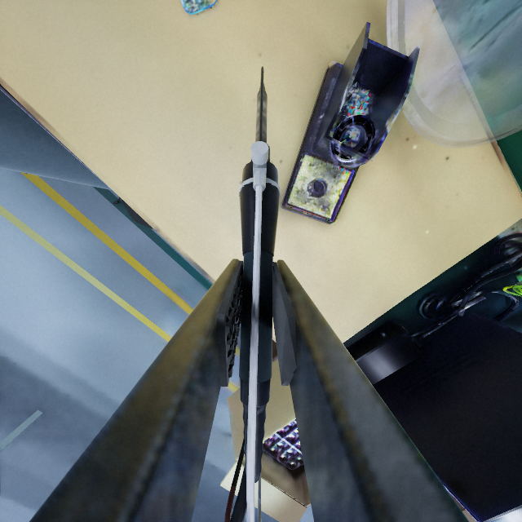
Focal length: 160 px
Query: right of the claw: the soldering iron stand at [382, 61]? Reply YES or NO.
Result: YES.
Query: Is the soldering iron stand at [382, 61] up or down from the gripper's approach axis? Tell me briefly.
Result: Shift up.
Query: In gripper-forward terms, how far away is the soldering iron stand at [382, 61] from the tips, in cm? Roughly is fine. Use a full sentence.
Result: Along the gripper's pointing direction, the soldering iron stand at [382, 61] lies ahead of the fingertips by 10 cm.
